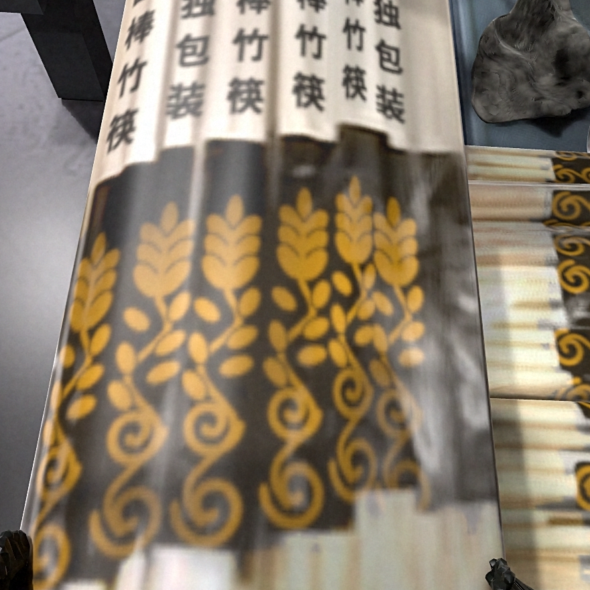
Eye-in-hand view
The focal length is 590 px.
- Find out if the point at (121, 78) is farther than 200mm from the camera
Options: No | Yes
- No
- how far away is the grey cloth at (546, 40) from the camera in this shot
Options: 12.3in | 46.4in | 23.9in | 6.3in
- 12.3in
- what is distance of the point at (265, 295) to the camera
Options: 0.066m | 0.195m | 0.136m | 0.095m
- 0.095m
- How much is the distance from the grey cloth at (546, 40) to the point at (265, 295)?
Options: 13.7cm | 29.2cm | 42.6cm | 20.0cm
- 29.2cm
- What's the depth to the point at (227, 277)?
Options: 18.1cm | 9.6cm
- 9.6cm
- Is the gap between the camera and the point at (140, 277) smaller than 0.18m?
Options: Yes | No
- Yes
